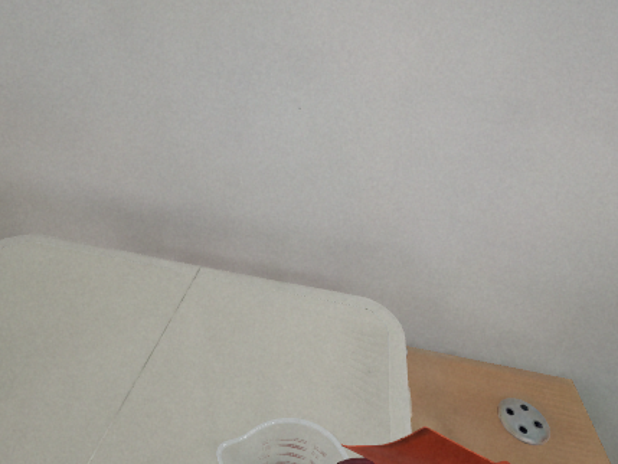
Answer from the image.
<question>What distance separates the surface at (x=510, y=301) from the camera?</question>
<answer>70.7 cm from the camera.</answer>
<question>Which one's nearer, the surface at (x=172, y=450) or the surface at (x=306, y=15)?</question>
<answer>Going with the surface at (x=172, y=450).</answer>
<question>Which is closest to the camera between the surface at (x=56, y=232) and the surface at (x=12, y=440)?</question>
<answer>The surface at (x=12, y=440) is the nearer one.</answer>
<question>How far is it from the surface at (x=306, y=15) over to the surface at (x=56, y=232)?</question>
<answer>Somewhere around 60.4 cm.</answer>
<question>Does the surface at (x=614, y=56) lie beyond 22 cm of the camera?</question>
<answer>yes</answer>
<question>Need depth of the surface at (x=562, y=74) from the camera.</question>
<answer>49.4 cm or so.</answer>
